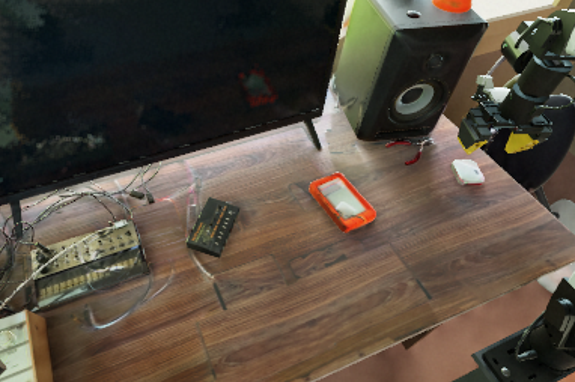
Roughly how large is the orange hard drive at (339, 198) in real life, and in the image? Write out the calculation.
Real size ≈ 12.7 cm
Edges: (322, 179), (362, 225)
Size in pixels = √((362 − 322)² + (225 − 179)²) = 61 px
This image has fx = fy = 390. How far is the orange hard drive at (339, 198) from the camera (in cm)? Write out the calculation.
Depth = focal length × real size / size in pixels = 390 × 12.7 / 61 = 81.2 cm
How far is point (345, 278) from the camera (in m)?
0.703
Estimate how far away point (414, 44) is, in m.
0.714
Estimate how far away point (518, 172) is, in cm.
140.5
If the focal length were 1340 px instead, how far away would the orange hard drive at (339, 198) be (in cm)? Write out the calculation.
Depth = focal length × real size / size in pixels = 1340 × 12.7 / 61 = 279.0 cm
